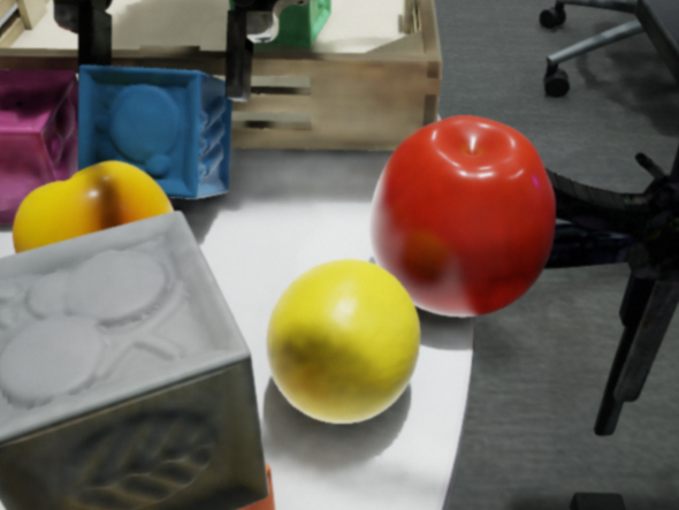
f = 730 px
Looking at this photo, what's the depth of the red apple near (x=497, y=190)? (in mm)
260 millimetres
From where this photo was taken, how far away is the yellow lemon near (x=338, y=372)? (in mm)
230 millimetres
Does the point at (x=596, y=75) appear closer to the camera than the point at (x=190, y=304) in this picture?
no
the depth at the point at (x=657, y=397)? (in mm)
1178 millimetres
